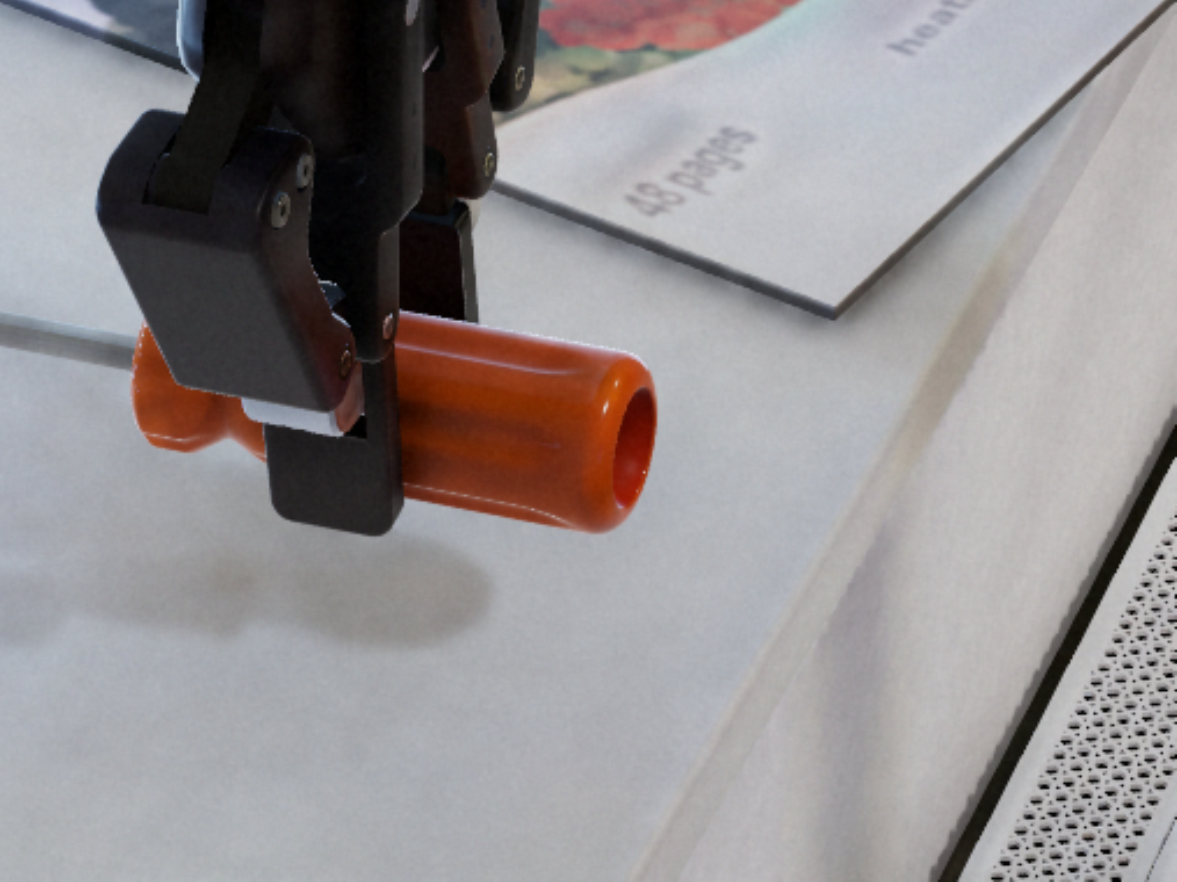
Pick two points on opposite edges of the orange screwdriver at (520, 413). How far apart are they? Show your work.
Physical size: about 3.1 cm
Endpoints: (502, 517), (535, 334)
Size in the image = sqrt((535 - 502)^2 + (517 - 334)^2) = 186 px
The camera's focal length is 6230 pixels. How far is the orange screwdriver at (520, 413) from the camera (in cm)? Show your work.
Distance = focal length * physical size / size in the image = 6230 * 3.1 / 186 = 103.8 cm
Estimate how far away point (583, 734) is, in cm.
101.9
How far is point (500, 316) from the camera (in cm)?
111.4
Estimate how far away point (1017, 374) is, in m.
1.239
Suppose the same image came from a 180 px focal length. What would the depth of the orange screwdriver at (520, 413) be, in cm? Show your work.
Distance = focal length * physical size / size in the image = 180 * 3.1 / 186 = 3.0 cm
